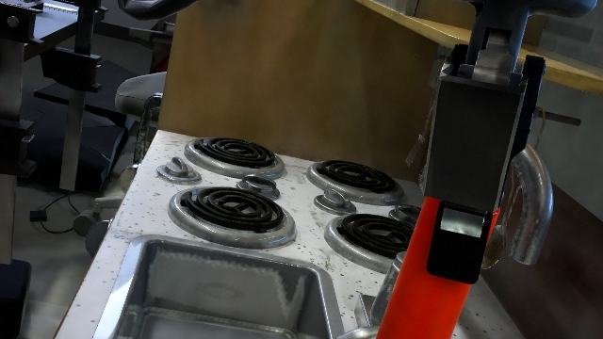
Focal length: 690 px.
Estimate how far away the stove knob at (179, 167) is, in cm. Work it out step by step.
Real span ≈ 3.4 cm
Endpoints: (165, 164), (193, 171)
Span in the image = √((193 − 165)² + (171 − 164)²) = 29 px
Distance = focal length × real span ÷ span in the image = 690 × 3.4 ÷ 29 = 80.9 cm
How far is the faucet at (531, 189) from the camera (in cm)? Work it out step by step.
Real span ≈ 7.7 cm
Endpoints: (529, 264), (533, 146)
Span in the image = √((533 − 529)² + (264 − 146)²) = 118 px
Distance = focal length × real span ÷ span in the image = 690 × 7.7 ÷ 118 = 45.0 cm
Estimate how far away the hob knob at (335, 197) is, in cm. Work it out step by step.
Real span ≈ 3.5 cm
Endpoints: (324, 194), (350, 203)
Span in the image = √((350 − 324)² + (203 − 194)²) = 28 px
Distance = focal length × real span ÷ span in the image = 690 × 3.5 ÷ 28 = 86.2 cm
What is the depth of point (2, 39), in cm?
53.1
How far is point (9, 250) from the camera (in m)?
0.600
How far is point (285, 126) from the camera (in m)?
0.982
